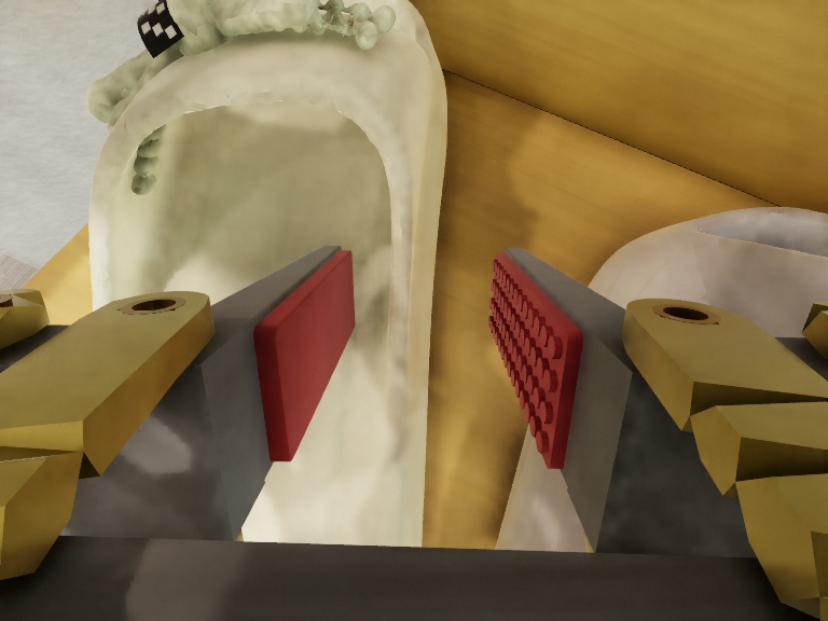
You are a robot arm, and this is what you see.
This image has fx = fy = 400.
The side of the gripper that pixel (x=486, y=183) is on is the right.
The move that takes the tool tip to pixel (x=585, y=240), in its own frame, is 2.5 inches right, 0.2 inches up and 2.2 inches forward.
Along the tool axis, pixel (x=486, y=183) sits beyond the tool tip by 2.9 inches.
